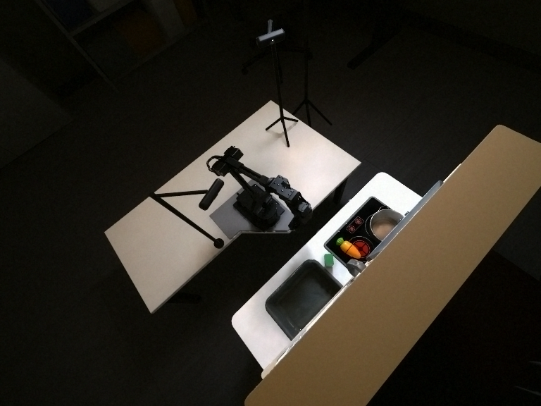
Would you say the surface at 251,60 lies more than 1 meter from where the camera is? Return a boolean. true
what is distance of the surface at 480,139 to the camera ~1.52 meters
Check whether the surface at 392,94 lies at a greater depth than the surface at 273,207. Return a boolean. true
Checking: how far is the surface at 486,87 from my camera right now? ~1.68 meters
